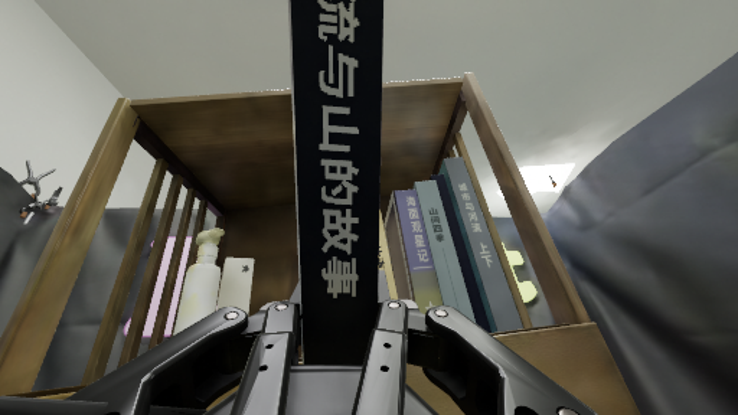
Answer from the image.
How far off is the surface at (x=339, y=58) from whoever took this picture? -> 10.0 centimetres.
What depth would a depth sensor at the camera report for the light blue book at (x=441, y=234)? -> 41.2 centimetres.
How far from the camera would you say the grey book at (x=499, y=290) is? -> 37.1 centimetres.
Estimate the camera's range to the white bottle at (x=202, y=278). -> 36.4 centimetres.
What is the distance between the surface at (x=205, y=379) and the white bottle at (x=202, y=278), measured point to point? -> 30.8 centimetres.
